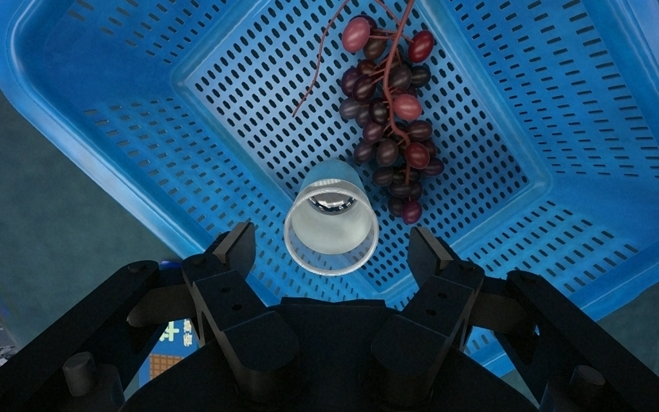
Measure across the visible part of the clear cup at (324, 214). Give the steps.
Real size ≈ 5.1 cm
Opposite edges: (294, 200), (377, 241)
Size in the image = √((377 - 294)² + (241 - 200)²) = 93 px
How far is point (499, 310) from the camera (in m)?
0.10
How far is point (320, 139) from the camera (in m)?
0.25
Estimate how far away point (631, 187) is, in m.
0.20
